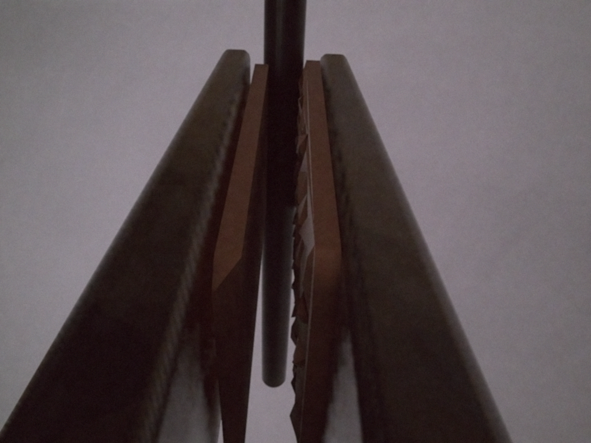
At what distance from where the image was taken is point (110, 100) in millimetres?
264

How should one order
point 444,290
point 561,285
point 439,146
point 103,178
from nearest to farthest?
point 444,290 < point 561,285 < point 439,146 < point 103,178

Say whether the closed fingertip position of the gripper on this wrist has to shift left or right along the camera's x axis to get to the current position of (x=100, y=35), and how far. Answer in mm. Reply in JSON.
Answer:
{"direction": "left", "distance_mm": 97}

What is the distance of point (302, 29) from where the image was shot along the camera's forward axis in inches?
2.97

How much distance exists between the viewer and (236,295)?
1.63 inches

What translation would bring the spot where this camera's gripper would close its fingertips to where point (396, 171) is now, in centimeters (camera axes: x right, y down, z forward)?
(4.0, -0.6, 11.8)

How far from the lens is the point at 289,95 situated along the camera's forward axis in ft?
0.262

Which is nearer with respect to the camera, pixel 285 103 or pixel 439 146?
pixel 285 103

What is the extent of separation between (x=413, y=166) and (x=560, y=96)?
0.055 metres

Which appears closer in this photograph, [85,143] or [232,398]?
[232,398]

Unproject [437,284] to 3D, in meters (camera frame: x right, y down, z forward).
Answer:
(0.009, 0.004, 0.036)

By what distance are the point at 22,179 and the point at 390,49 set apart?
19.1 centimetres

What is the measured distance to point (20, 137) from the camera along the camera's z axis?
0.281 m

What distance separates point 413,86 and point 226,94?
16.0 cm

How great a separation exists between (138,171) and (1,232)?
8.3cm

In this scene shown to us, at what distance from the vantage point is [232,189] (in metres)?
0.048

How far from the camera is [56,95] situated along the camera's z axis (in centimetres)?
27.8

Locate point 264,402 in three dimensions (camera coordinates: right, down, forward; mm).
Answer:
(-11, 68, 201)

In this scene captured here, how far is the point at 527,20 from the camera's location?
0.199 meters

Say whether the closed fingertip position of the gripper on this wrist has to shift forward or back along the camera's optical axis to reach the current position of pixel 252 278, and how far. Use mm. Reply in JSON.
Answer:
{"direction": "back", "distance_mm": 30}

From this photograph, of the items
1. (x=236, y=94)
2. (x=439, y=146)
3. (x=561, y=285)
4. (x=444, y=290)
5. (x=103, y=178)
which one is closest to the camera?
(x=444, y=290)

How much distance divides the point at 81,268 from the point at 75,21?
0.441 ft

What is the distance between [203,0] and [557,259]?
0.193 m

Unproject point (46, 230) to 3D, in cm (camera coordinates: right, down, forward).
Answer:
(-11.9, 0.4, 25.9)

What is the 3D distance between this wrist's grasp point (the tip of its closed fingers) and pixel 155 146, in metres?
0.175

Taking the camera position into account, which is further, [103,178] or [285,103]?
[103,178]

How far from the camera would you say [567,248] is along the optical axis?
0.177m
